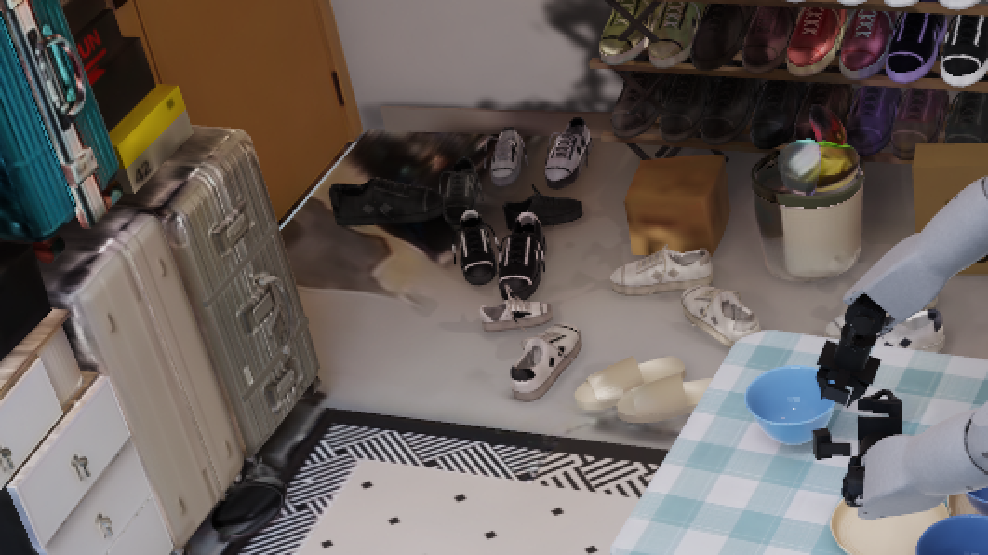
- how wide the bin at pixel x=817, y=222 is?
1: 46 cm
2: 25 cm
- 2
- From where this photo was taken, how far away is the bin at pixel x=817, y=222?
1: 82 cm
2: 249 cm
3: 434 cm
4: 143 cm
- 3
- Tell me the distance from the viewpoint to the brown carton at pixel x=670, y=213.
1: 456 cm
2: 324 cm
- 1
